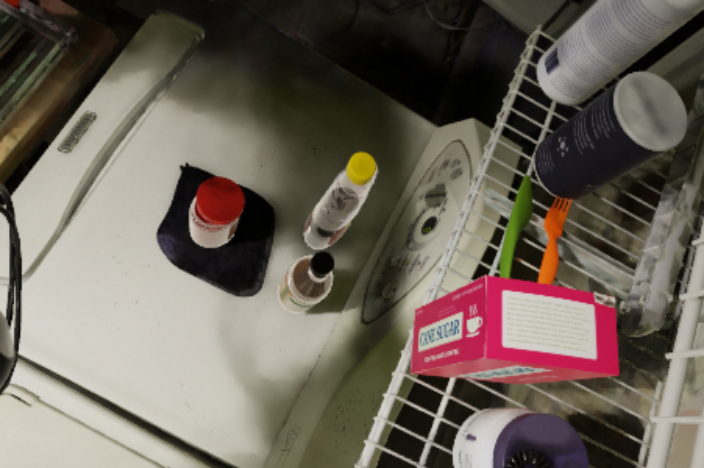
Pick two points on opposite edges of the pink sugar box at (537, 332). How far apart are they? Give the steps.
True size: about 18.1 cm
Edges: (413, 321), (616, 340)
Size in pixels = sqrt((616 - 413)^2 + (340 - 321)^2) = 204 px
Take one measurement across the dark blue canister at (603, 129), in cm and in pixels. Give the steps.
True size: about 8.2 cm
Edges: (586, 104), (631, 171)
Size in pixels = sqrt((631 - 586)^2 + (171 - 104)^2) = 81 px
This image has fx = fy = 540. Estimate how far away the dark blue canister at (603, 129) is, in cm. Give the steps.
Distance = focal length * true size / size in pixels = 540 * 8.2 / 81 = 54.7 cm
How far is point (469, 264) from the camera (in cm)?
77.1
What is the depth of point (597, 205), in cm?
102.1
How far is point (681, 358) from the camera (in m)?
0.20
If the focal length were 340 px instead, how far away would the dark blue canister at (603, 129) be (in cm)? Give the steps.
Distance = focal length * true size / size in pixels = 340 * 8.2 / 81 = 34.4 cm
